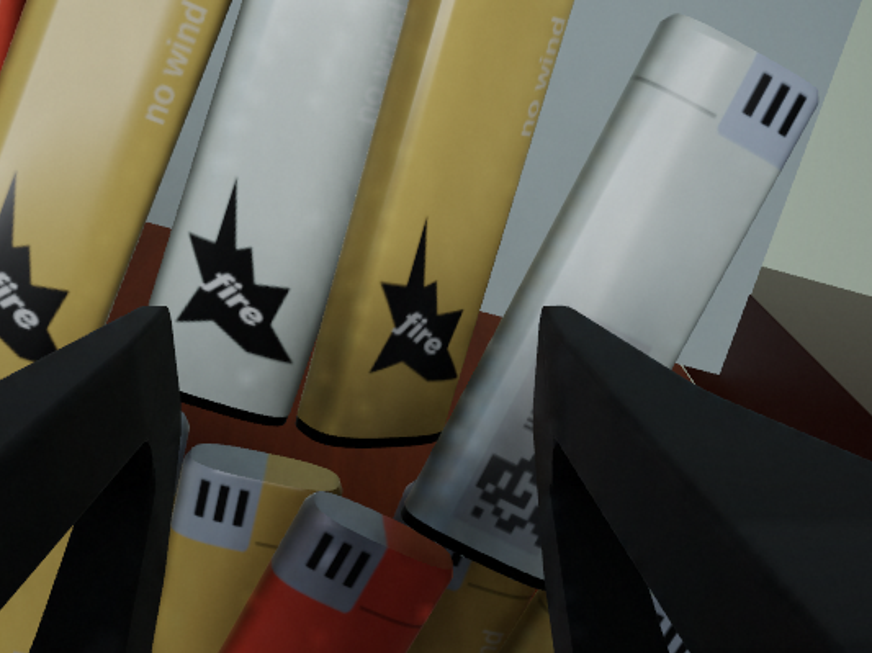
Is the closest approach of the TCP's axis to the surface at <350, 637> within 4 cm? Format: JSON Answer: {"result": false}
what's the side-to-side gap from the fingers to the surface at <702, 148>
(Unit: cm) Format: JSON Positive means right. Answer: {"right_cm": 4.6}
In a straight line, how far is the surface at <406, 575> from the fingertips? (Unit: cm) Format: JSON Answer: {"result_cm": 6.6}
How far must you still advance to be level with the surface at <702, 148>? (Unit: cm) Format: JSON Answer: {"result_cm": 5.4}
how far forward must the claw go to be level with the surface at <350, 637>
(Unit: cm) Format: JSON Answer: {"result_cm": 2.7}
